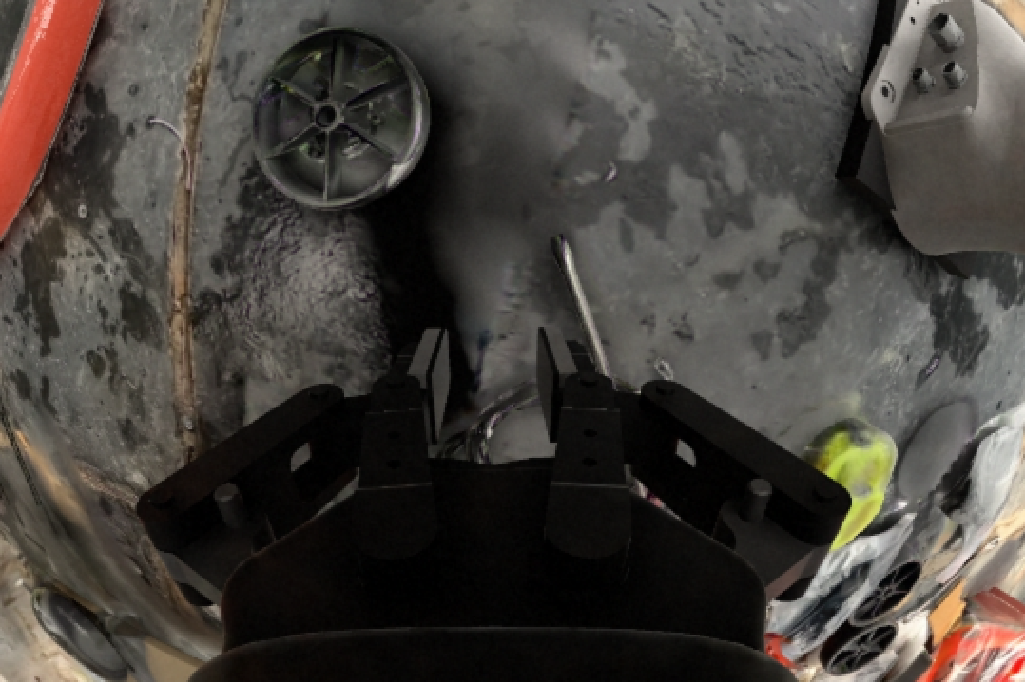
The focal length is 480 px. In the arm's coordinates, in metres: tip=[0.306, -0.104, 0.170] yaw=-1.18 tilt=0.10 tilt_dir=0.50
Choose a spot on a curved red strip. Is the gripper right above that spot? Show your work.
Curved red strip: at (6, 137)
Where the gripper would land: (495, 284)
Gap right in the image ≈ -0.371 m
Gap up in the image ≈ 0.134 m
Image right, in the arm's axes = (cos(yaw), sin(yaw)) = (cos(-1.18), sin(-1.18)) = (0.381, -0.925)
Image up, in the arm's axes = (-sin(yaw), cos(yaw)) = (0.925, 0.381)
Move = gap right × image right + gap up × image up = -0.371 × (0.381, -0.925) + 0.134 × (0.925, 0.381) = (-0.017, 0.394) m
New position = tip + move = (0.306, -0.104) + (-0.017, 0.394) = (0.289, 0.290) m
Distance to move = √((-0.017)² + 0.394²) = 0.394 m
Lined up (within 0.02 m)? 0.394 ≥ 0.02, so no
